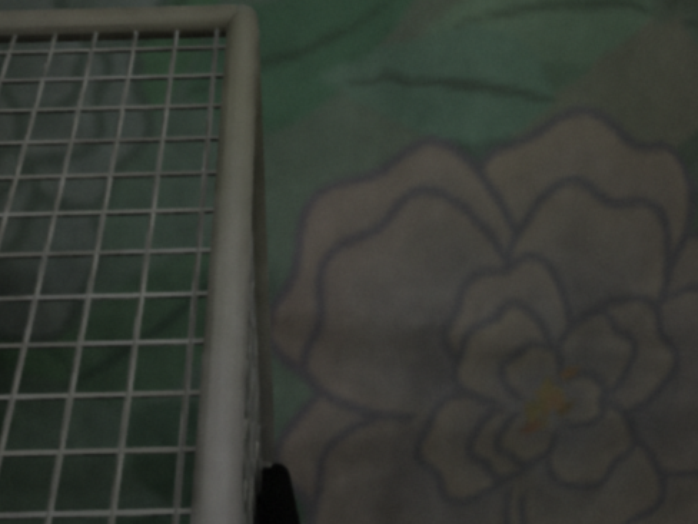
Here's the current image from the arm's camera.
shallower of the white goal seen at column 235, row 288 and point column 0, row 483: the white goal seen at column 235, row 288
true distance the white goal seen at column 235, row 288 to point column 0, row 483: 140 mm
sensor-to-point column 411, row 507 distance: 228 mm
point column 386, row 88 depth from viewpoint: 207 mm
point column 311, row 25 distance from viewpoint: 200 mm
